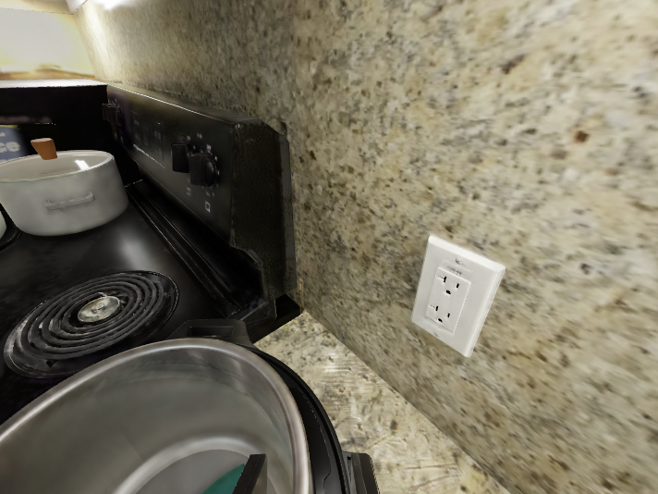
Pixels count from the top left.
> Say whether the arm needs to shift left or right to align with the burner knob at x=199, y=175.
Left
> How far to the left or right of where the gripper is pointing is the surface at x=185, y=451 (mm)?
Left 130mm
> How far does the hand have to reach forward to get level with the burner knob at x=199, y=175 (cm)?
Around 25.4cm
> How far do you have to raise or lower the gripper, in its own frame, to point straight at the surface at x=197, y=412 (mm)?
Down 50mm
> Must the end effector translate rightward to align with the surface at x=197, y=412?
Nope
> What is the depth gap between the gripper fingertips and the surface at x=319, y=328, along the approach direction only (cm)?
Around 41.4cm
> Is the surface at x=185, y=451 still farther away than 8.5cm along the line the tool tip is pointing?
Yep
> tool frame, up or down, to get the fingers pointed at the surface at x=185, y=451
Down
